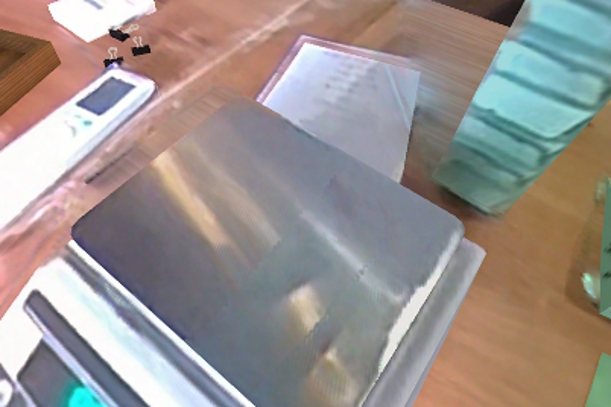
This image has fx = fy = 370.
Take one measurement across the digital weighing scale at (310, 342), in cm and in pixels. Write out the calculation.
Actual span ≈ 17.7 cm
Edges: (127, 179), (398, 343)
Span in the image = √((398 − 127)² + (343 − 179)²) = 317 px
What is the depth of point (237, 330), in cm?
17.9
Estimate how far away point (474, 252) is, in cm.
21.9
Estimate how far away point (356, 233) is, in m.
0.212
